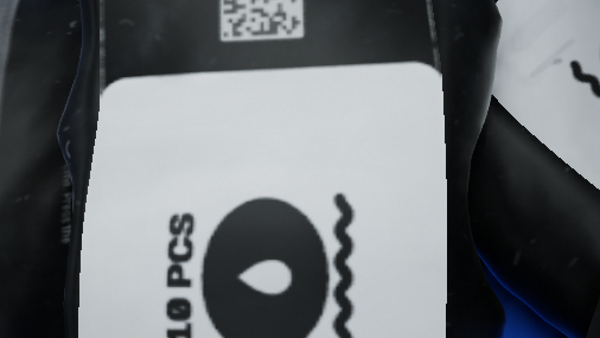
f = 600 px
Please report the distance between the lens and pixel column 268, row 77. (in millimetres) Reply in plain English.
Pixel column 268, row 77 appears at a camera distance of 94 mm.
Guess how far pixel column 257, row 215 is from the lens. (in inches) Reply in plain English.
Pixel column 257, row 215 is at a depth of 3.6 in.
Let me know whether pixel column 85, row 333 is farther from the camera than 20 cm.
no
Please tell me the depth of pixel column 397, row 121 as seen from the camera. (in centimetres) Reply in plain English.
Seen from the camera, pixel column 397, row 121 lies at a depth of 9.1 cm.
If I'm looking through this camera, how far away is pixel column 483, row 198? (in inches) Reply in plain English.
Pixel column 483, row 198 lies at roughly 4.4 in from the camera.
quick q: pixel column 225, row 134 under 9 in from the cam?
yes
